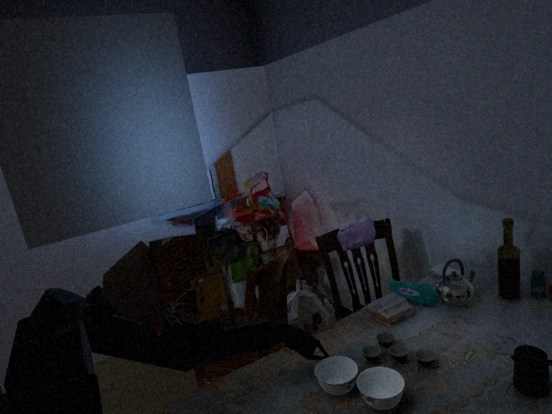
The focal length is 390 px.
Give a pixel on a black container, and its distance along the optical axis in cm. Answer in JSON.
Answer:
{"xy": [530, 379], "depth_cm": 103.4}

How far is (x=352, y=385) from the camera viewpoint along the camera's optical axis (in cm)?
114.9

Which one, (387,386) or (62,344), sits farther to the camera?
(387,386)

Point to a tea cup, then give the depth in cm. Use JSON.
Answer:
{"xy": [395, 350], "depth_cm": 130.0}

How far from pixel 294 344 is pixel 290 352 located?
22.3 cm

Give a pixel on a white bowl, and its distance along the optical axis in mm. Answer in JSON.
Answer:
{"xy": [341, 381], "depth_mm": 1211}

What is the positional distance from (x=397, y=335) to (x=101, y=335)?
985mm

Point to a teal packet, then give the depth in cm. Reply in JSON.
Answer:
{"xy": [429, 297], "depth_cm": 158.9}

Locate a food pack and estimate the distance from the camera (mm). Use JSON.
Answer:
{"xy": [379, 310], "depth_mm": 1508}

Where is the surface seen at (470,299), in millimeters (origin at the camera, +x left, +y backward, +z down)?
(-737, -1487, 351)

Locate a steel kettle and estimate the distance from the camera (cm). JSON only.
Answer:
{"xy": [461, 287], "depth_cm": 148.5}

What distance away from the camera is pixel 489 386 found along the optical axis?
1107mm

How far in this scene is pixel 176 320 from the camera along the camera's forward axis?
2.34 metres

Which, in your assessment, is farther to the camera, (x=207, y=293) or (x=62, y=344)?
(x=207, y=293)

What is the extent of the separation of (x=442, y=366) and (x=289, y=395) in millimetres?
485

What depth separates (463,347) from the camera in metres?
1.29

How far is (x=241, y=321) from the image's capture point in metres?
2.25

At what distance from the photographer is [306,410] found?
3.712 feet

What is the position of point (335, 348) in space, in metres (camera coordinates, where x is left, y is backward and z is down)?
(-0.212, -1.390, 0.502)

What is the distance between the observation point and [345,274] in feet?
6.58

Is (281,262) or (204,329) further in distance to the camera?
(281,262)

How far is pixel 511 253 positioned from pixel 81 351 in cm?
144.2

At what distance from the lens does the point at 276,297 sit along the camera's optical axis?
2.00 meters
